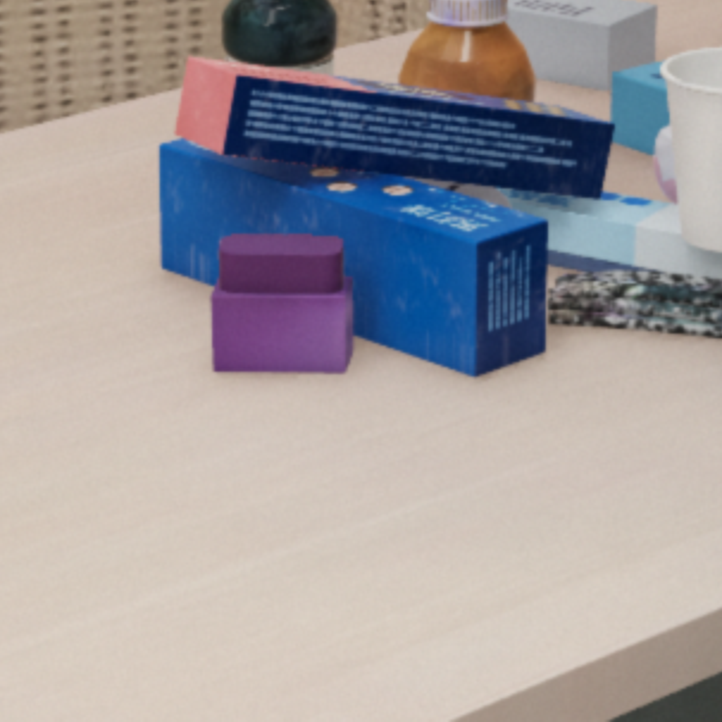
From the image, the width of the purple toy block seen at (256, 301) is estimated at 0.2 feet.
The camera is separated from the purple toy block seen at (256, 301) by 4.9 feet.
